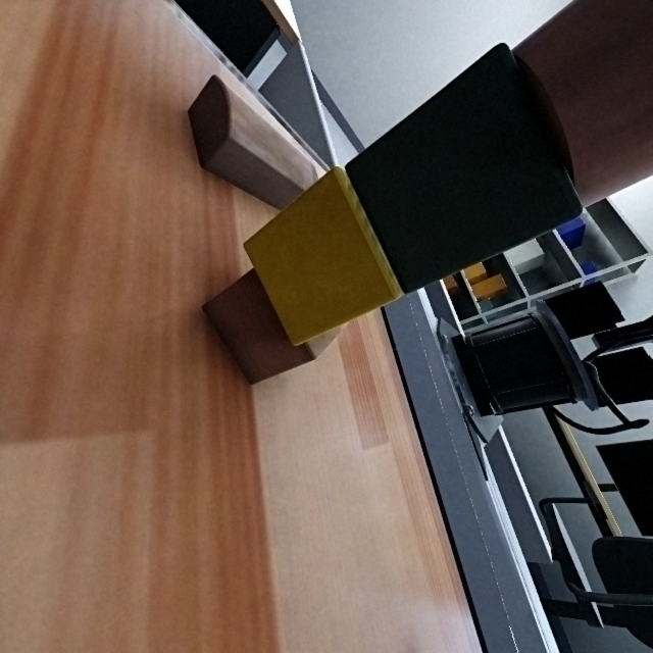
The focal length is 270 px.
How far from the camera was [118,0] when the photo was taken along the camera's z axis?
0.10m

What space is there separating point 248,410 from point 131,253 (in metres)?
0.05

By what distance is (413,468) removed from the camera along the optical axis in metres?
0.16

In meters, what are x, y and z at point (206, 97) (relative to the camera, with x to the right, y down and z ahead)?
(-0.047, -0.090, 0.105)

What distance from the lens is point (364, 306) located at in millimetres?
54

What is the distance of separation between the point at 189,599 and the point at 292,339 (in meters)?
0.06

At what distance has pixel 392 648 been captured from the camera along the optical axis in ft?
0.30

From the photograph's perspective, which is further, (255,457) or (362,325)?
(362,325)

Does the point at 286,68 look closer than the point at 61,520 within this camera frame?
No

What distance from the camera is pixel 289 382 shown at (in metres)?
0.10

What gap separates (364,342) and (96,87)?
0.15 meters

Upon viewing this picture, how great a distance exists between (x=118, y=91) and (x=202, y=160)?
0.094 ft

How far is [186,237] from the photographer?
0.286 ft

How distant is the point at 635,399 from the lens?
222 millimetres

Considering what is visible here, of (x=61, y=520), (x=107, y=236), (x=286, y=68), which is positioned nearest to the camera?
(x=61, y=520)

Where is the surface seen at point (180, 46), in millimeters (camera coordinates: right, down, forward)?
(-69, -132, 126)

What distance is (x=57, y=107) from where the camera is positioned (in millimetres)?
70

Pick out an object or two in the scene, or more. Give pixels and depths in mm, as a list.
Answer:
- wooden block [235,155]: 105 mm
- yellow block [329,280]: 56 mm
- green block [459,193]: 44 mm
